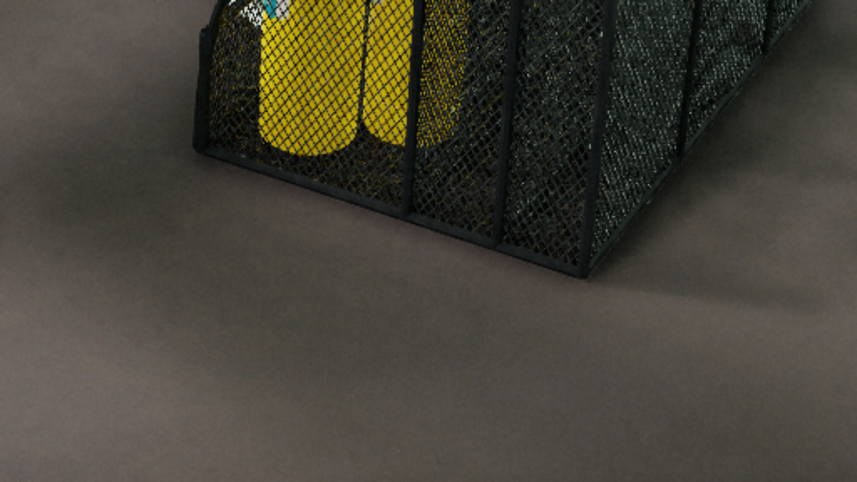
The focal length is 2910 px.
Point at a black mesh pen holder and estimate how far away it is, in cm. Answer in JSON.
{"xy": [516, 84], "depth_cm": 82.8}
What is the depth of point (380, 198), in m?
0.872
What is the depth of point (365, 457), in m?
0.779
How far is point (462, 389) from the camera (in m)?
0.806
